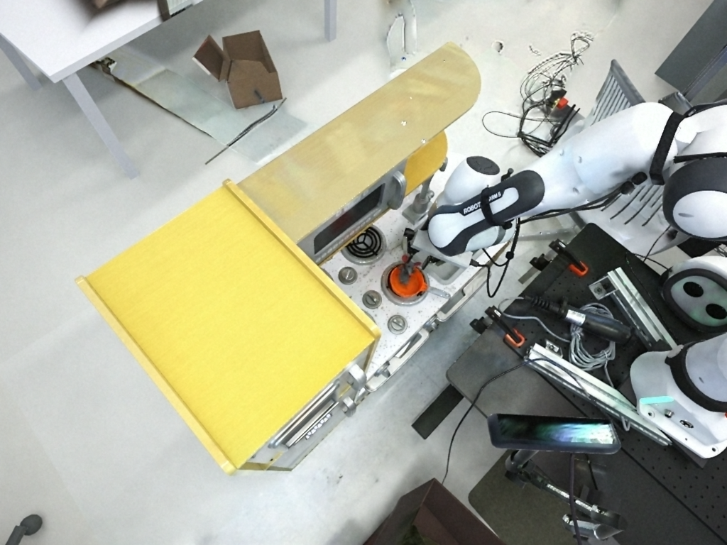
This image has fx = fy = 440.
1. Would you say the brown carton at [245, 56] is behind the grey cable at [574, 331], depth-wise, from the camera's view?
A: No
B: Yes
B
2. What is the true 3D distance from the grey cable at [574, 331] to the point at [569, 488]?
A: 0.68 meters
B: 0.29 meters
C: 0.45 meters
C
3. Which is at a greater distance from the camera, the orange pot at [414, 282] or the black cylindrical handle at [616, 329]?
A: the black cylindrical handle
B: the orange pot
B
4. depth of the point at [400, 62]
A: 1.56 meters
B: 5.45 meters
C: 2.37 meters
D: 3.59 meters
C
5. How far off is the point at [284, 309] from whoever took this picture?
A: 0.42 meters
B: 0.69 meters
B
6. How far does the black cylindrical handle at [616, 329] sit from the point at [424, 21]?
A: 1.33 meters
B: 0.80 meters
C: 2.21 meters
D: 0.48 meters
C
